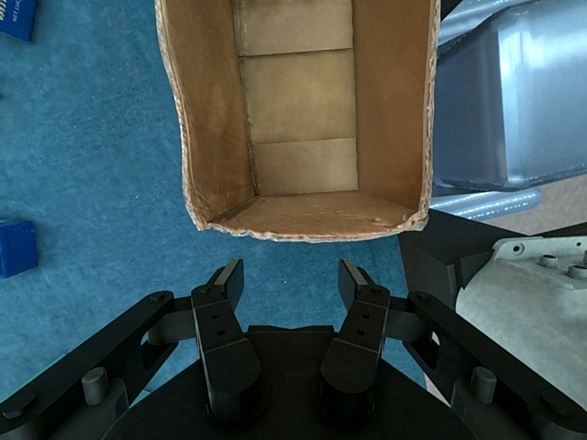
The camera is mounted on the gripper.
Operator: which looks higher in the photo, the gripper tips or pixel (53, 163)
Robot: Pixel (53, 163).
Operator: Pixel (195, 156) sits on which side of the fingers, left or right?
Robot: Left.
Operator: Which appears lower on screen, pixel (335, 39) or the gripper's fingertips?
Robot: The gripper's fingertips.
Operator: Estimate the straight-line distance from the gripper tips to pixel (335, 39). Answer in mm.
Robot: 264 mm.
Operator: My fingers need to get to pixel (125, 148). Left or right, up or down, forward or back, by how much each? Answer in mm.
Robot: Left 206 mm, up 93 mm and forward 163 mm.
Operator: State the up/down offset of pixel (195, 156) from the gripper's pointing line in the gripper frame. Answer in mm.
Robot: Up 74 mm.
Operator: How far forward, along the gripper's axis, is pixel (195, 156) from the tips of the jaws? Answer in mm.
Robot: 11 mm.
